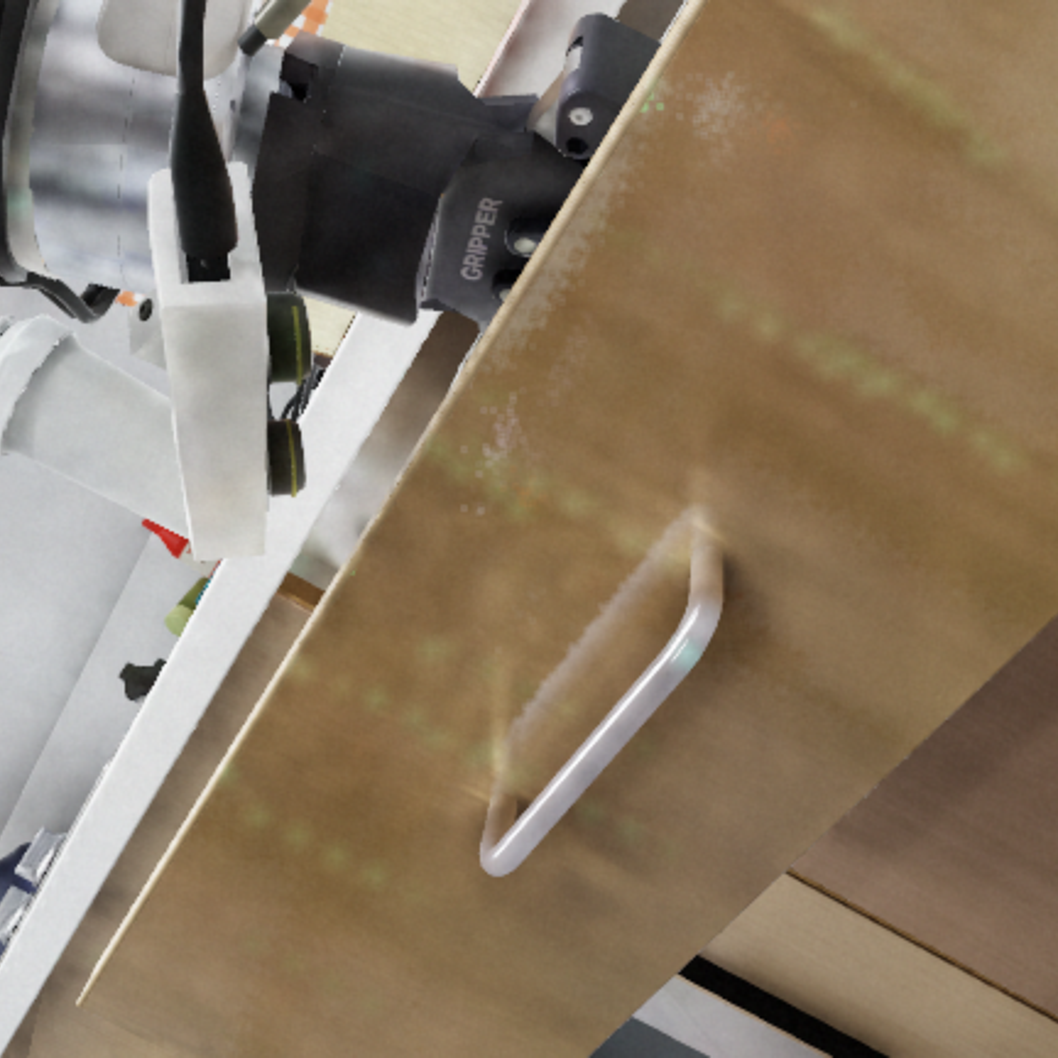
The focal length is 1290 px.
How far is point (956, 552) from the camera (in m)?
0.31
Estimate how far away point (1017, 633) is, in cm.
31.5
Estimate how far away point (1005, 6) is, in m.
0.24
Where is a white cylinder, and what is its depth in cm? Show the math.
Pixel: (108, 456)
Endpoints: (94, 491), (144, 384)
Size in the image = √((144 − 94)² + (491 − 384)²) = 118 px
True size ≈ 8.0 cm
Depth = focal length × true size / size in the image = 1290 × 8.0 / 118 = 87.5 cm
